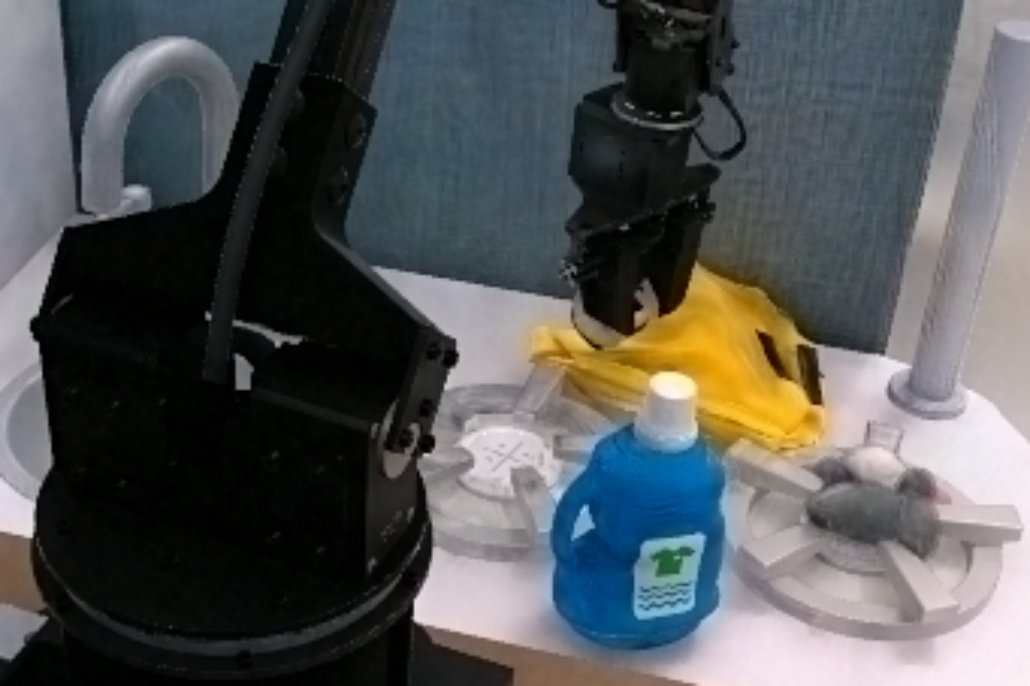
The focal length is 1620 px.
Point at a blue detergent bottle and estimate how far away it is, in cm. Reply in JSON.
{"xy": [663, 581], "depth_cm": 66.2}
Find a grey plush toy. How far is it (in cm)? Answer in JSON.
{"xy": [880, 488], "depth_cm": 72.2}
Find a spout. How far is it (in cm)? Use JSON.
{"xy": [194, 58], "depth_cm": 78.7}
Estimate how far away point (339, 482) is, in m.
0.372
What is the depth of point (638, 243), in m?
0.721
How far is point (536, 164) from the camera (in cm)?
87.8
